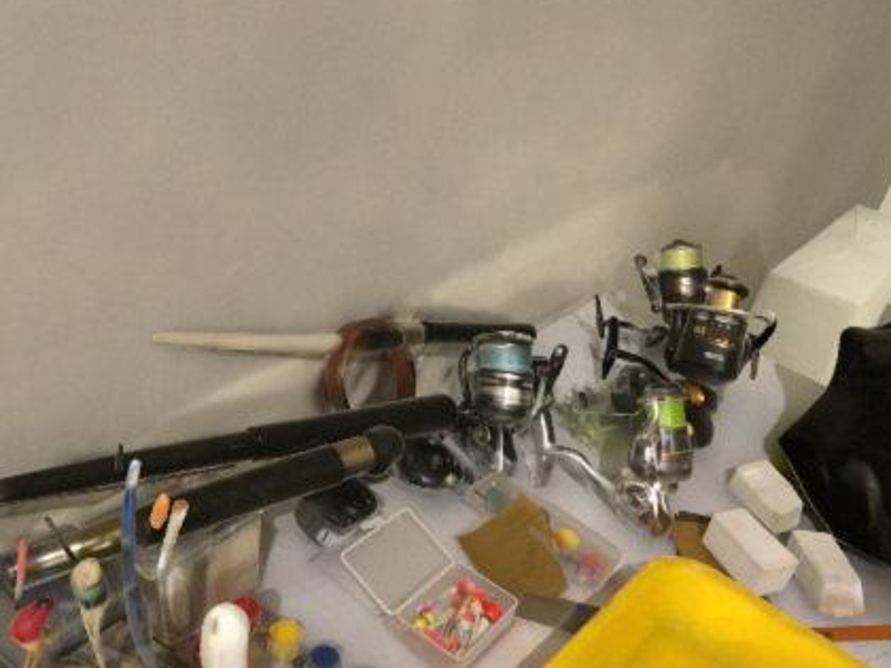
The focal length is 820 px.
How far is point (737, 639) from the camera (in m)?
0.545
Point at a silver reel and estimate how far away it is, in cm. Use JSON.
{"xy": [662, 463], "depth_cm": 61.9}
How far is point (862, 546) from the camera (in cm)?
65.2
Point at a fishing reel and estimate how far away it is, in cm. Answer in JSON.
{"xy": [508, 397], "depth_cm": 63.3}
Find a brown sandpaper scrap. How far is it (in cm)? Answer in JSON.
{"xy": [514, 571], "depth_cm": 57.3}
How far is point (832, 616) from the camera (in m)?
0.609
